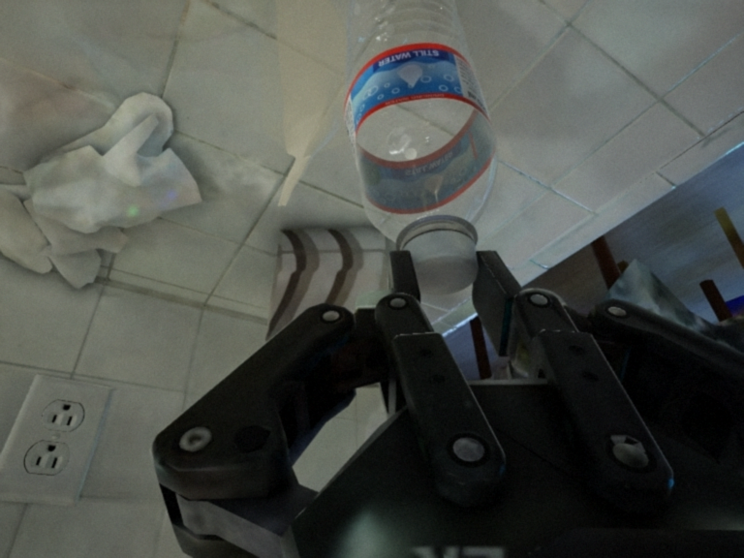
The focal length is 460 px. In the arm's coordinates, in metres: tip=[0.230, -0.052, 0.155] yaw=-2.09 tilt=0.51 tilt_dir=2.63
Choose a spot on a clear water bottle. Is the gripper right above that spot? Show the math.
Clear water bottle: at (431, 171)
Spot straight below the gripper: (401, 18)
Gap right in the picture ≈ -0.002 m
Gap up in the picture ≈ 0.024 m, ignoring height (the point only appears below the landing spot because of the viewpoint)
Picture right, in the arm's axes = (cos(yaw), sin(yaw)) = (cos(-2.09), sin(-2.09)) = (-0.496, -0.868)
Picture up, in the arm's axes = (-sin(yaw), cos(yaw)) = (0.868, -0.496)
Move = gap right × picture right + gap up × picture up = -0.002 × (-0.496, -0.868) + 0.024 × (0.868, -0.496) = (0.022, -0.010) m
Goal = tip + move = (0.230, -0.052) + (0.022, -0.010) = (0.252, -0.062) m
Distance to move = √(0.022² + (-0.010)²) = 0.024 m
Lined up (within 0.02 m)? 0.024 ≥ 0.02, so no
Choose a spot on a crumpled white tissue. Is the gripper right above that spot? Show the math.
Crumpled white tissue: at (97, 163)
Spot straight below the gripper: (401, 18)
Gap right in the picture ≈ -0.240 m
Gap up in the picture ≈ -0.113 m
Picture right, in the arm's axes = (cos(yaw), sin(yaw)) = (cos(-2.09), sin(-2.09)) = (-0.496, -0.868)
Picture up, in the arm's axes = (-sin(yaw), cos(yaw)) = (0.868, -0.496)
Move = gap right × picture right + gap up × picture up = -0.240 × (-0.496, -0.868) + (-0.113) × (0.868, -0.496) = (0.021, 0.264) m
Goal = tip + move = (0.230, -0.052) + (0.021, 0.264) = (0.251, 0.212) m
Distance to move = √(0.021² + 0.264²) = 0.265 m
Lined up (within 0.02 m)? 0.265 ≥ 0.02, so no
